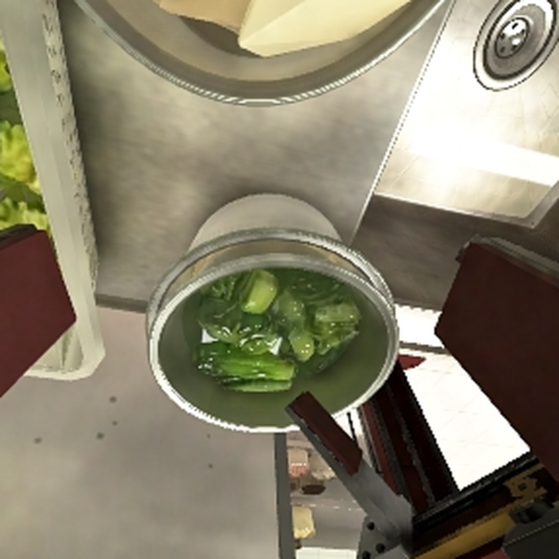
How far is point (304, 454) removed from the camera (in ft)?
5.510

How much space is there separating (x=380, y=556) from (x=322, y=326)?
143 mm

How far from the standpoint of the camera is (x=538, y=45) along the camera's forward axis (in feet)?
1.895

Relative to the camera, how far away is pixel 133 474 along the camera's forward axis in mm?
361

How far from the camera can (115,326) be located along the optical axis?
54.7 cm

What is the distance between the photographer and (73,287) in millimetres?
184

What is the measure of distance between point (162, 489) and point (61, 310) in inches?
17.36

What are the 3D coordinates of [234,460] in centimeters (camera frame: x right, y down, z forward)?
(-8.3, 33.1, 46.9)

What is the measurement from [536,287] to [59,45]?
10.80 inches

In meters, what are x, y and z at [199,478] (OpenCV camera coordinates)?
(-0.129, 0.324, 0.410)

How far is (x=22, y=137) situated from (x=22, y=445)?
0.355 m

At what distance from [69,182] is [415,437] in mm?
843

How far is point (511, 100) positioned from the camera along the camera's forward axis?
60.8 centimetres

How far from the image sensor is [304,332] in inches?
9.04

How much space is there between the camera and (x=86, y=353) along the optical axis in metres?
0.211

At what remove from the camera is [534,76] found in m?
0.596

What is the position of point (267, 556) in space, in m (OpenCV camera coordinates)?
(-0.020, 0.426, 0.376)
